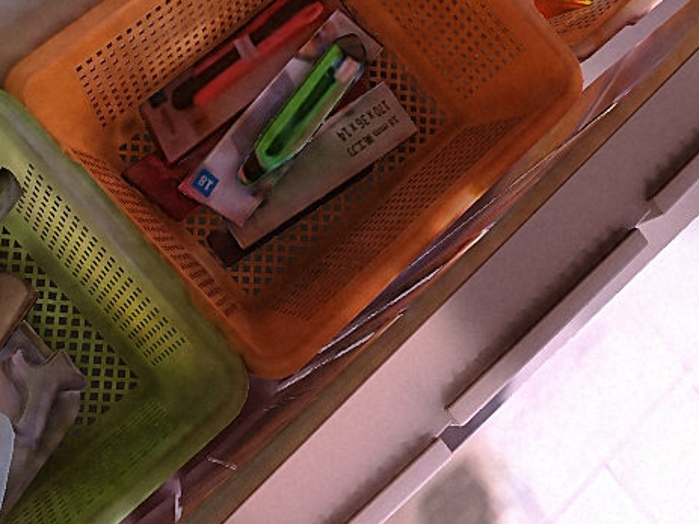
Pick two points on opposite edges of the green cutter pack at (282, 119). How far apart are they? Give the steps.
True size ≈ 5.8 cm
Edges: (256, 97), (309, 141)
Apparent size = √((309 − 256)² + (141 − 97)²) = 69 px
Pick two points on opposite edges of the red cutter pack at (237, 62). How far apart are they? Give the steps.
True size ≈ 5.5 cm
Edges: (221, 42), (261, 92)
Apparent size = √((261 − 221)² + (92 − 42)²) = 64 px
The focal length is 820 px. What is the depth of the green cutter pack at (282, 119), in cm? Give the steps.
Distance from the camera = focal length × true size / apparent size = 820 × 5.8 / 69 = 68.9 cm
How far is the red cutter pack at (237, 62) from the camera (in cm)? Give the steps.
Distance from the camera = focal length × true size / apparent size = 820 × 5.5 / 64 = 70.5 cm
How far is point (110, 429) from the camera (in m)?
0.66
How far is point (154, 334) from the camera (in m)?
0.62
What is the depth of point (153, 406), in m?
0.64
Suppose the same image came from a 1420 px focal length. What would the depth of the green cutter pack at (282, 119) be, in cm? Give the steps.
Distance from the camera = focal length × true size / apparent size = 1420 × 5.8 / 69 = 119.4 cm
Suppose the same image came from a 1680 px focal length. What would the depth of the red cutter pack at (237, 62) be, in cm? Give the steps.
Distance from the camera = focal length × true size / apparent size = 1680 × 5.5 / 64 = 144.4 cm
